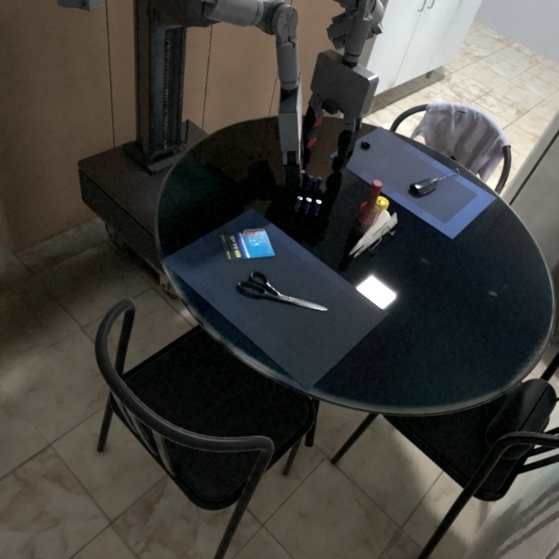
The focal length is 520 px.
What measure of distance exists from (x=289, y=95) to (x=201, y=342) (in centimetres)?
66.8

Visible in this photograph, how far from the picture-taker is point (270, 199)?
1413mm

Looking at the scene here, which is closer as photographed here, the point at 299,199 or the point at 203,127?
the point at 299,199

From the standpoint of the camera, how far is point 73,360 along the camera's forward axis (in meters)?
1.772

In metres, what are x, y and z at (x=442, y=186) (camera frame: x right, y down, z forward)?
(0.505, -0.288, 1.609)

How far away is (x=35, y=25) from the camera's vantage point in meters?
1.505

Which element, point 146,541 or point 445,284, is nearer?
point 445,284

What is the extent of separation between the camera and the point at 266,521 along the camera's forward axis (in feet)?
5.085

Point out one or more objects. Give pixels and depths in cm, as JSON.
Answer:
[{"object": "black handled scissors", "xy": [285, 298], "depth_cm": 118.5}, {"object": "chair", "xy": [503, 179], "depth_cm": 173.2}, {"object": "blue placemat", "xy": [287, 330], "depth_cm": 113.4}]

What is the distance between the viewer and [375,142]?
1.703 meters

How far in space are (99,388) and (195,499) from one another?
72.6 centimetres

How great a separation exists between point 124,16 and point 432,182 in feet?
3.725

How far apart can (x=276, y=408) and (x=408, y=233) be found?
0.595m

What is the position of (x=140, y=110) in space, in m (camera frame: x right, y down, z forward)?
(-0.484, -0.587, 1.798)

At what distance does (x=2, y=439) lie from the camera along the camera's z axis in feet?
5.118

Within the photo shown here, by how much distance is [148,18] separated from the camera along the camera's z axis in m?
1.492

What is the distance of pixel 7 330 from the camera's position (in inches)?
70.85
